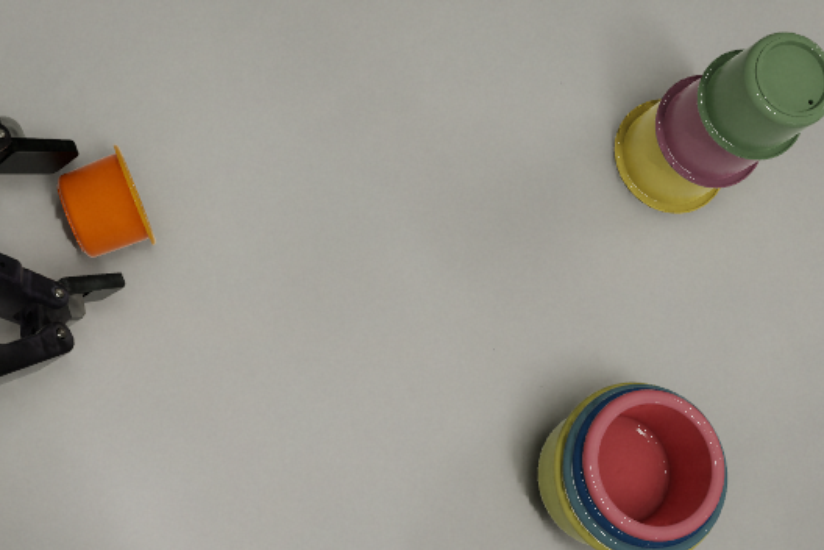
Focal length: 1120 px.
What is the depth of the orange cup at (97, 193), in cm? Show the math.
Physical span ≈ 4.1 cm
Opposite edges: (86, 164), (119, 248)
Span in pixels = √((119 - 86)² + (248 - 164)²) = 90 px
Depth = focal length · physical span / span in pixels = 1120 · 4.1 / 90 = 51.0 cm
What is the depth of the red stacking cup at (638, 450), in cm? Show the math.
Physical span ≈ 6.9 cm
Opposite edges: (599, 411), (706, 519)
Span in pixels = √((706 - 599)² + (519 - 411)²) = 152 px
Depth = focal length · physical span / span in pixels = 1120 · 6.9 / 152 = 50.8 cm
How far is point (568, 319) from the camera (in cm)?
58.7
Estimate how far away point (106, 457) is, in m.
0.535
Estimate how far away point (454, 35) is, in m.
0.606
